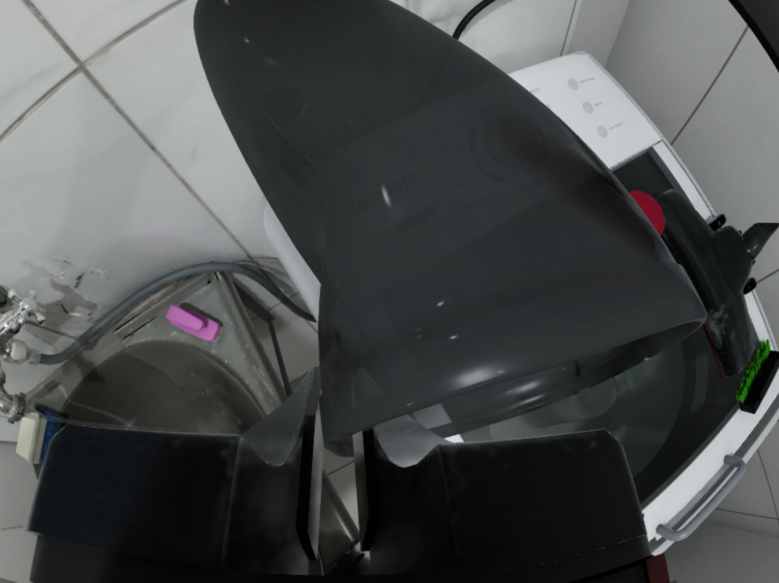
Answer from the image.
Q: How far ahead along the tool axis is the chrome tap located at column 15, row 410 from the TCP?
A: 6.8 cm in the pointing direction.
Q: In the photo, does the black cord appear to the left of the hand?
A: No
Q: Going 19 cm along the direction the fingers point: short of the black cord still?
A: Yes
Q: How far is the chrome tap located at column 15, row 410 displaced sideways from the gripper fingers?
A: Close to 36.1 cm to the left.
